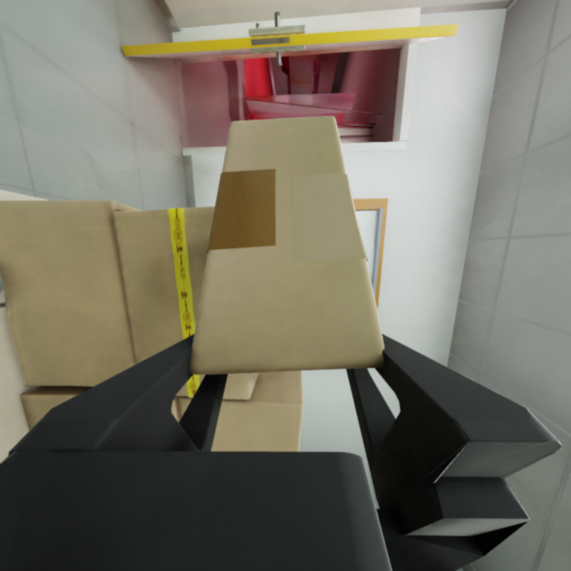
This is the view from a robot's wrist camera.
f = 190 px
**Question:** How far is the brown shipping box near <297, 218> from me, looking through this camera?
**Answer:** 8.8 cm

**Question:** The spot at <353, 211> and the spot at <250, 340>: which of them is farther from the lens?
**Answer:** the spot at <353, 211>

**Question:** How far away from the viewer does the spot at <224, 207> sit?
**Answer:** 9.3 cm

